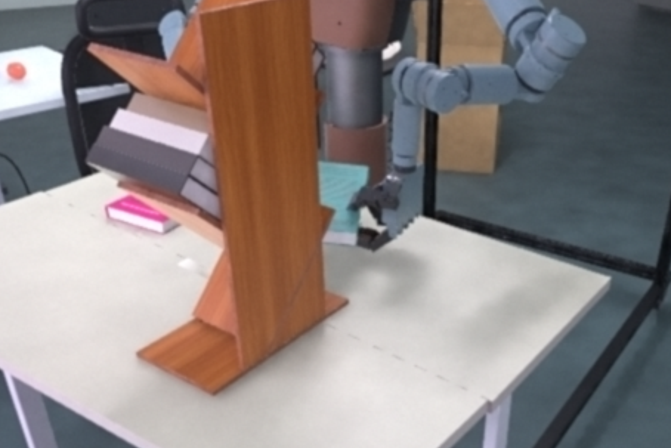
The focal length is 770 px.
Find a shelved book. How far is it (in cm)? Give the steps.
Location: (110, 163)
Opposite edges: (90, 152), (218, 204)
Size in pixels = sqrt((218 - 90)^2 + (204 - 152)^2) = 138 px
Real size: about 18.7 cm
Distance from the camera = focal length * real size / size in pixels = 770 * 18.7 / 138 = 104.3 cm
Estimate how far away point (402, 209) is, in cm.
135.2
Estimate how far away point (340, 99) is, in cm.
182.7
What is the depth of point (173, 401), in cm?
106.8
